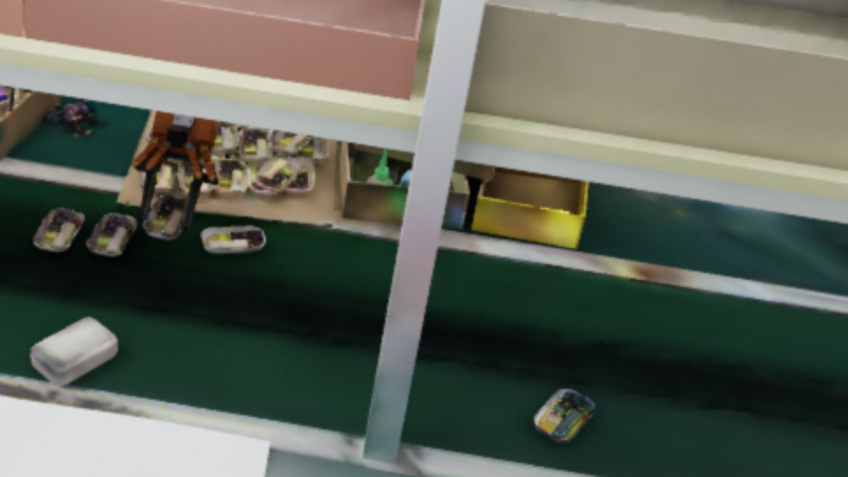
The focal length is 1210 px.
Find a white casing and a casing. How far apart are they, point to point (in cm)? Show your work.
White casing: at (74, 344), depth ≈ 144.2 cm
Casing: at (169, 227), depth ≈ 162.1 cm
Gap across the image ≈ 15.0 cm
Depth gap = 162.1 - 144.2 = 17.9 cm
Straight-line distance = sqrt(gap across the image^2 + depth gap^2) = sqrt(15.0^2 + 17.9^2) = 23.4 cm
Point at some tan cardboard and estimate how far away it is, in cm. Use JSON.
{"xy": [299, 208], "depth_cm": 176.0}
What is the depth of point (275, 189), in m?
1.751
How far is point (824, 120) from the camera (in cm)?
113.7
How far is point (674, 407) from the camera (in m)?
1.502
